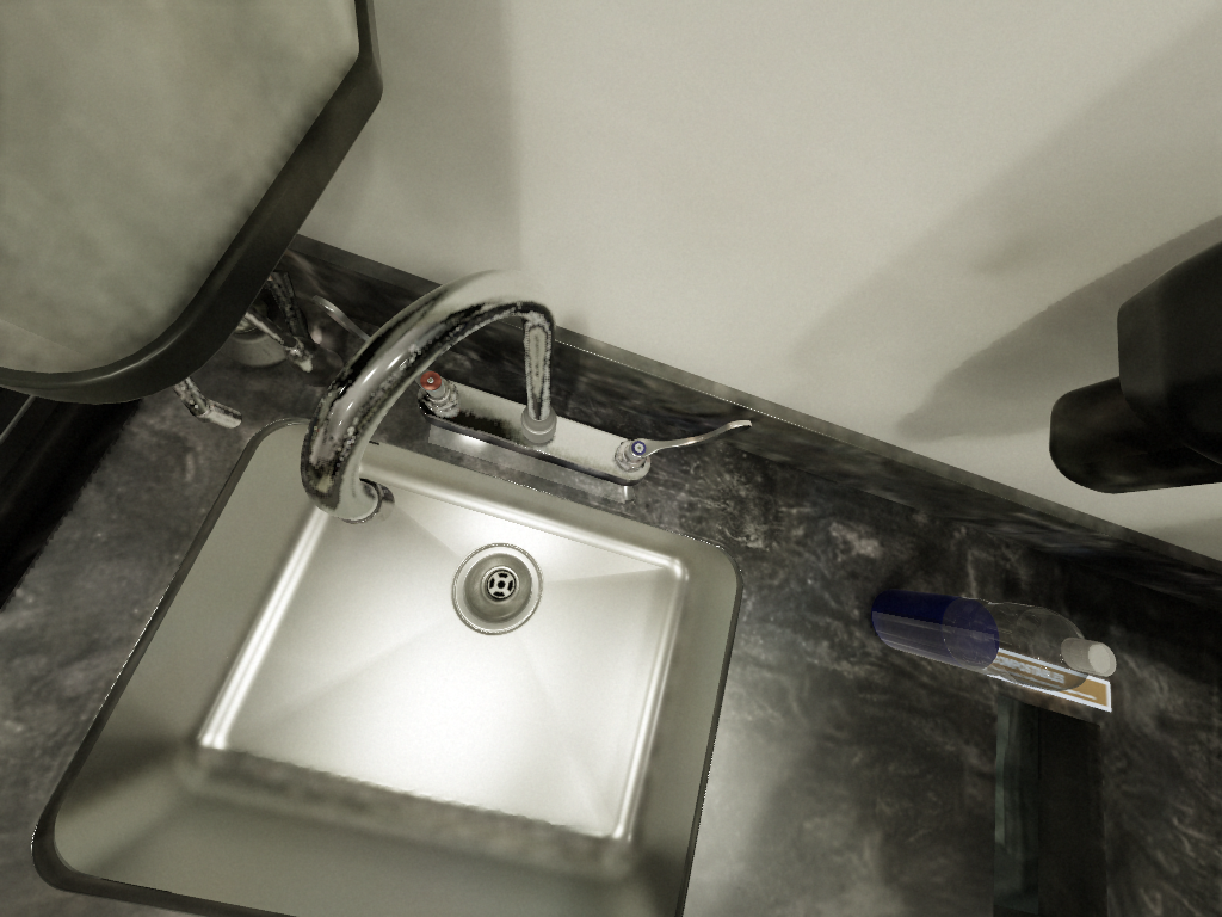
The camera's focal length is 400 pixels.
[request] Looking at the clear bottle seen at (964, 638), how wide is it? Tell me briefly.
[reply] Roughly 6.3 centimeters.
